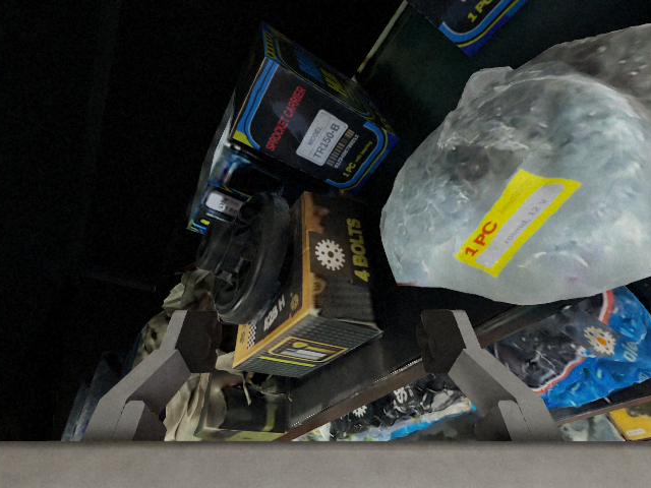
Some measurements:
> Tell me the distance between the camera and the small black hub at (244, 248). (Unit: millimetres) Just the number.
263
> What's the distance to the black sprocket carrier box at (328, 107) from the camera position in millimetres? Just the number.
285
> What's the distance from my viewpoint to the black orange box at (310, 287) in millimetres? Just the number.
238
